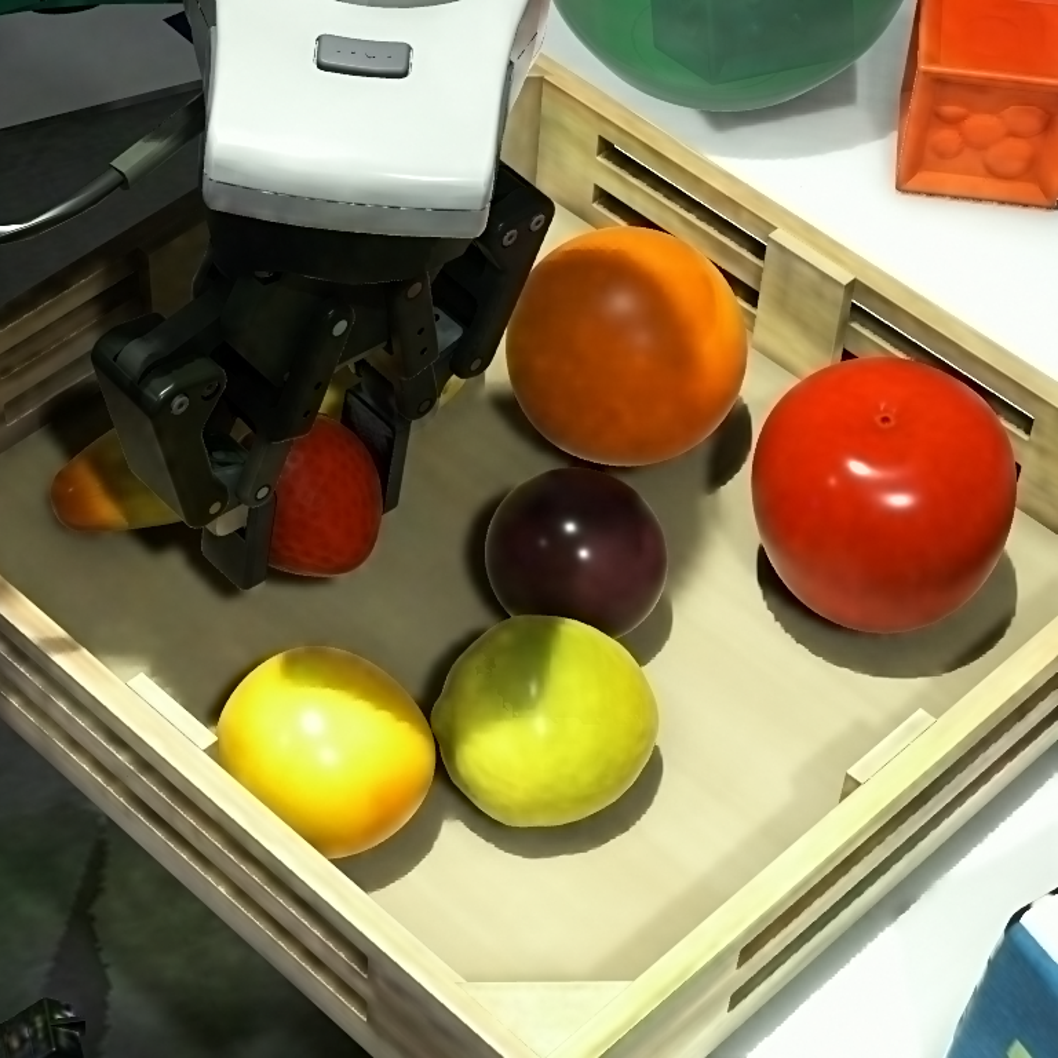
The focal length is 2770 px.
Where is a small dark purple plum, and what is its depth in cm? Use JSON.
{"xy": [547, 542], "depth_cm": 76.8}
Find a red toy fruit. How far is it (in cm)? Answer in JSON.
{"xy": [832, 493], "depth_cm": 75.6}
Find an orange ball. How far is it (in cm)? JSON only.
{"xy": [587, 350], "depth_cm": 80.2}
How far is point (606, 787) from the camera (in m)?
0.739
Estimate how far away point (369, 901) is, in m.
0.685
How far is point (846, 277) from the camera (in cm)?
83.9
